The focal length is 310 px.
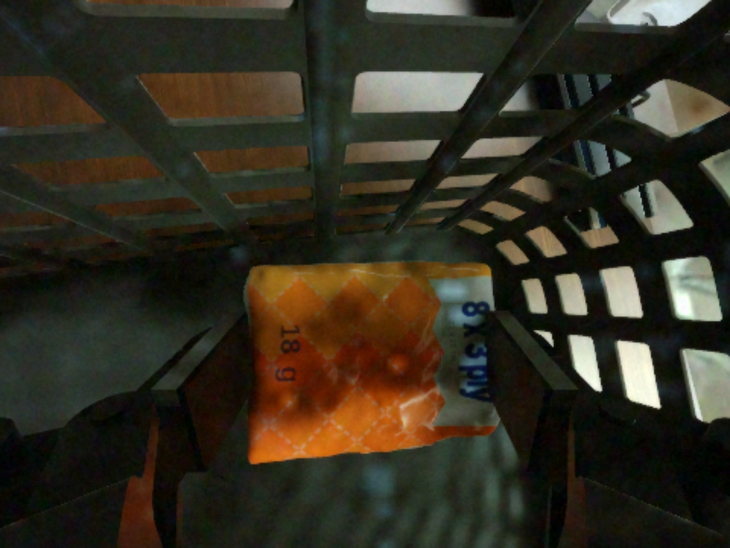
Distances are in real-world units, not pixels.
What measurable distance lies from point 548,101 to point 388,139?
22.8 centimetres

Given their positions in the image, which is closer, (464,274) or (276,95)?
(464,274)

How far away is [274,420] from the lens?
0.265 ft

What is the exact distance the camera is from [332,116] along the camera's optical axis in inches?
2.54

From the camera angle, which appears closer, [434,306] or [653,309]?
[434,306]

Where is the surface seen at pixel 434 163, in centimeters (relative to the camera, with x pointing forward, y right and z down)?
(9.3, 2.2, -3.4)

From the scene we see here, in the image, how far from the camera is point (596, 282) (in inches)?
5.03

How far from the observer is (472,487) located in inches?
7.00

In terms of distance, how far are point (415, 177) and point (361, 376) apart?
0.216 ft

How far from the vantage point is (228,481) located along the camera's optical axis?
16.0 cm

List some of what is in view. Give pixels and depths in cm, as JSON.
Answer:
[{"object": "orange tissue pack", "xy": [338, 337], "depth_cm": 8.3}, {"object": "grey plastic basket", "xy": [64, 312], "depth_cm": 15.5}]

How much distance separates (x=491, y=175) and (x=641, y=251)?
0.441 feet

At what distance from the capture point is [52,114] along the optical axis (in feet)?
0.61

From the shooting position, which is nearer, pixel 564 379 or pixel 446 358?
pixel 564 379

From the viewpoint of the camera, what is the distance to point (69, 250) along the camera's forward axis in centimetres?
11.9

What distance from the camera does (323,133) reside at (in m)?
0.07

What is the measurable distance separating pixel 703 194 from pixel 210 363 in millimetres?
142

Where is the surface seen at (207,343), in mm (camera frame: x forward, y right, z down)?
(76, -38, 17)
